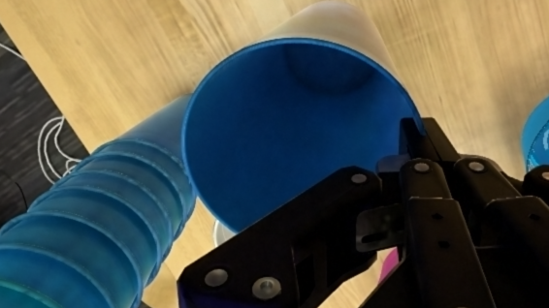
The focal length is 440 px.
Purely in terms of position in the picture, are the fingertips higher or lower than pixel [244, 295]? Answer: higher
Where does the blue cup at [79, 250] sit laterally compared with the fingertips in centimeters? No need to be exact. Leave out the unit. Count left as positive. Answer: +14
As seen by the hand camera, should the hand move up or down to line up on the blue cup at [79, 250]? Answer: down
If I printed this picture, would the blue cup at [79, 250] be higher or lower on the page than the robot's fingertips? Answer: lower
